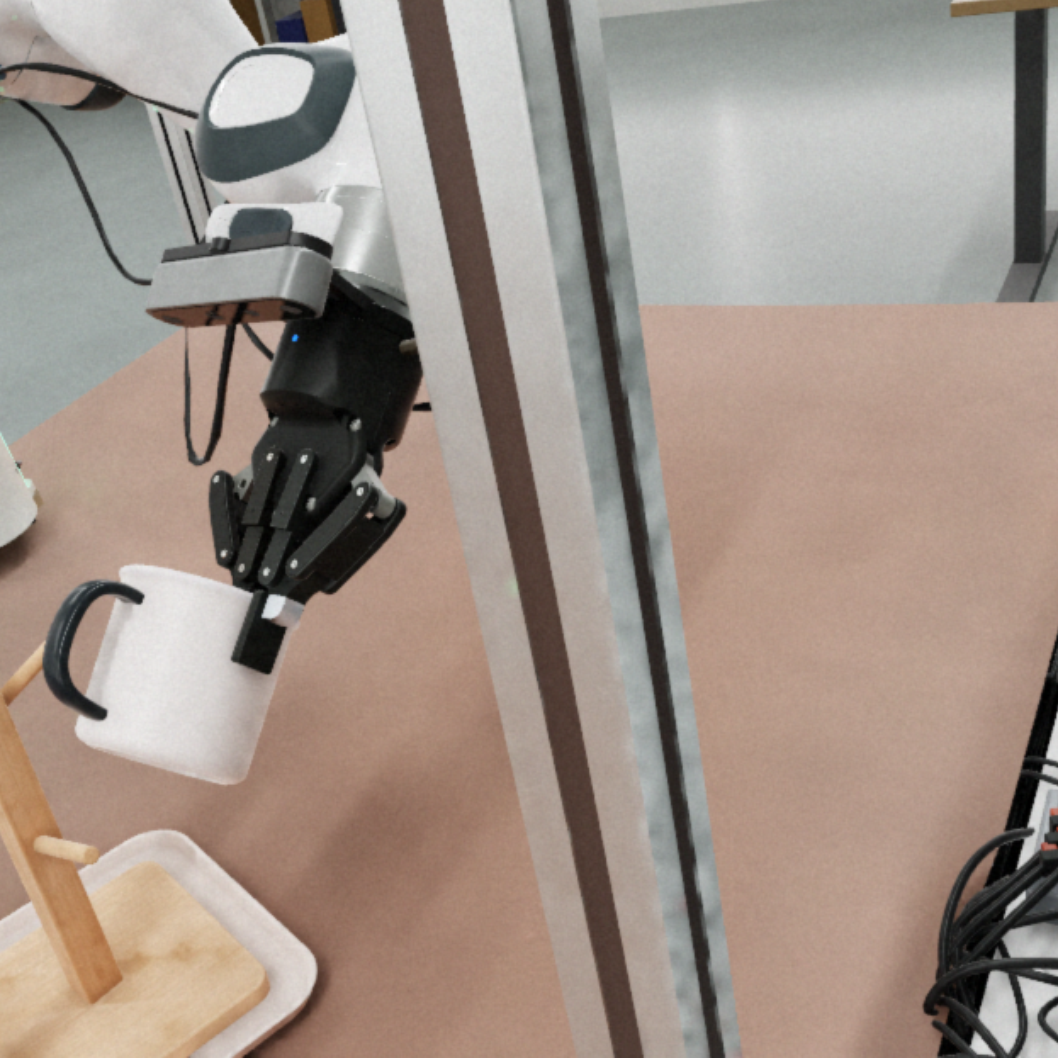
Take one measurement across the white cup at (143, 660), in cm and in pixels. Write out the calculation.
Real span ≈ 11.3 cm
Endpoints: (49, 629), (269, 702)
Span in pixels = √((269 − 49)² + (702 − 629)²) = 232 px
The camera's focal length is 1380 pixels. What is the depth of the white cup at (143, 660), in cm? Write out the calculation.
Depth = focal length × real span / span in pixels = 1380 × 11.3 / 232 = 67.2 cm
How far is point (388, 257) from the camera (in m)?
0.677
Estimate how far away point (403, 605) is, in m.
1.198
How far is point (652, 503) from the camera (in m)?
0.350
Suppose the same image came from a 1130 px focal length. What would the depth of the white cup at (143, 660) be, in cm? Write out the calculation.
Depth = focal length × real span / span in pixels = 1130 × 11.3 / 232 = 55.0 cm
